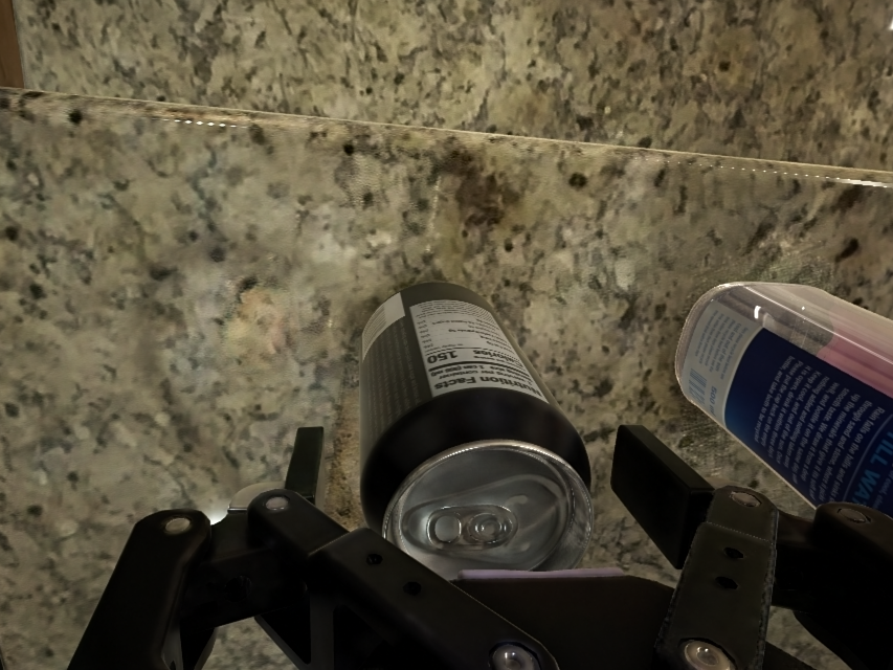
end effector line-up move for the point at (380, 291) (m): left 0.022; up 0.031
the point at (303, 25) from fingertips, gripper axes (m): left 0.060; up 0.161; forward 0.183
the point at (380, 291) depth (from camera) (m): 0.242
the point at (840, 158) left/right of gripper: right
the point at (840, 158) depth (m): 0.344
Image up/down needed from the tool axis for the point at (840, 158): up
